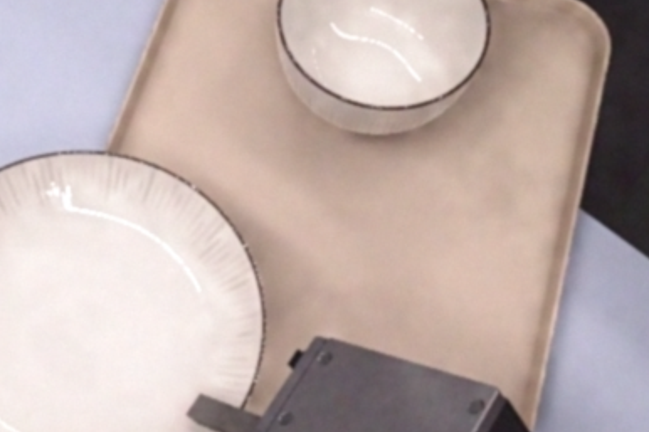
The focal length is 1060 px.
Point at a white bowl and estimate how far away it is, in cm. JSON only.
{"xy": [422, 15], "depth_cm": 62.9}
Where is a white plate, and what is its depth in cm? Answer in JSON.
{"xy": [47, 337], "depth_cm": 52.3}
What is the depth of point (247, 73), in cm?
64.0
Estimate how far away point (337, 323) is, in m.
0.58
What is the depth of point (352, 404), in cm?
34.7
